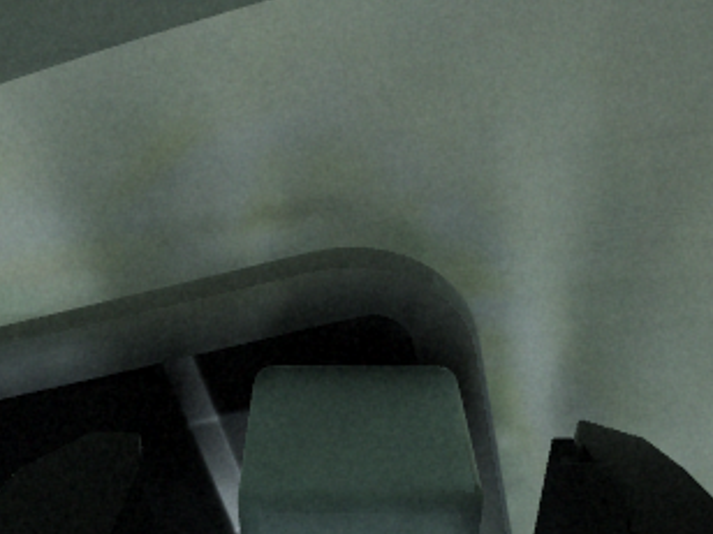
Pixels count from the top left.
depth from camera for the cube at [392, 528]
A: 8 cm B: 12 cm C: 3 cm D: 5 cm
A: 8 cm

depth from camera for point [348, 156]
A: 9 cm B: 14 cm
A: 9 cm

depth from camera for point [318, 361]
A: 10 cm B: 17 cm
A: 10 cm

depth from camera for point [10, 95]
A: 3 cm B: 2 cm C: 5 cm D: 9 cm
D: 9 cm

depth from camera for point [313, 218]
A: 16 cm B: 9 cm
B: 9 cm

